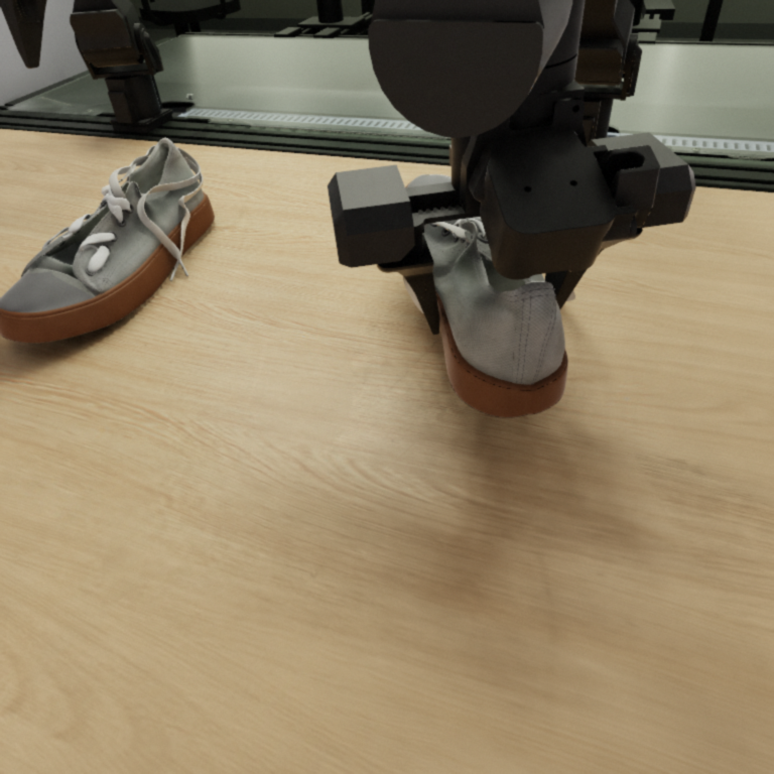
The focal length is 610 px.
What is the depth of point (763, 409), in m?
0.385
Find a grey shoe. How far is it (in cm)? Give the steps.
Location: (76, 290)
Endpoints: (72, 222), (144, 302)
Size in the image = √((144 - 72)² + (302 - 222)²) = 108 px
Real size ≈ 8.5 cm
Depth = focal length × real size / size in the image = 610 × 8.5 / 108 = 48.0 cm
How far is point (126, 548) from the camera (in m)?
0.334
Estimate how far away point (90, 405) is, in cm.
42.6
